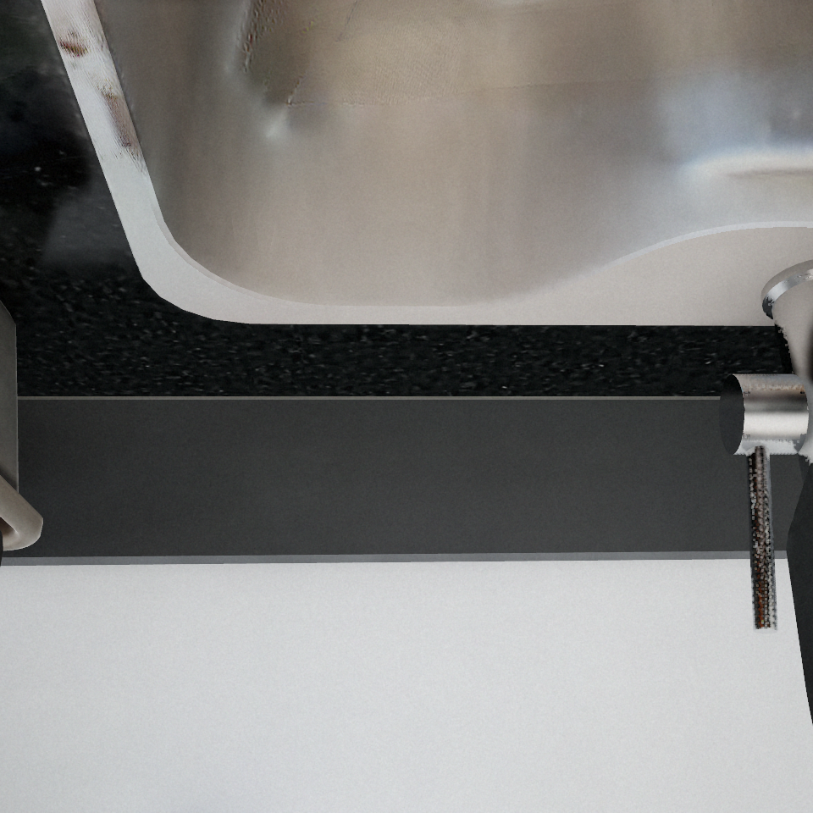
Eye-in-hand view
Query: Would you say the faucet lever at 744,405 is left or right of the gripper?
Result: Right
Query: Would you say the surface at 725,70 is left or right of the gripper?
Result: Right
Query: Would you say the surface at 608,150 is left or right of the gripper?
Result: Right
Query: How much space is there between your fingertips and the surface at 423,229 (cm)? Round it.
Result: 44 cm
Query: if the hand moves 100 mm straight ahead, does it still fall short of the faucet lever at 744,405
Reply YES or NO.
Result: YES
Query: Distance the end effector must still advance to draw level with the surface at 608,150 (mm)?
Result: 381 mm
